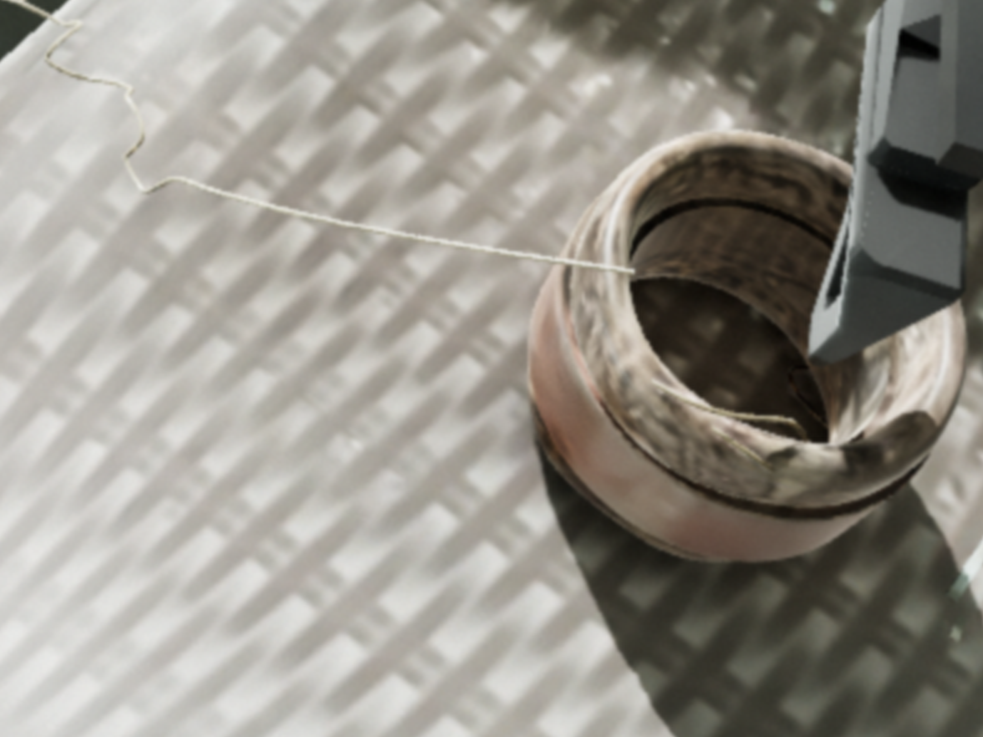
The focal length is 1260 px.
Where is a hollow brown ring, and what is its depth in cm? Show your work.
Position in the image: (625, 464)
Edge pixels: (602, 192), (864, 515)
Size in pixels = √((864 − 602)² + (515 − 192)²) = 416 px
Real size ≈ 9.6 cm
Depth = focal length × real size ÷ size in pixels = 1260 × 9.6 ÷ 416 = 29.1 cm
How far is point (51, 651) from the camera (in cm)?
25.9
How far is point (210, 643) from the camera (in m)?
0.270
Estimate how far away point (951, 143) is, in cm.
19.5
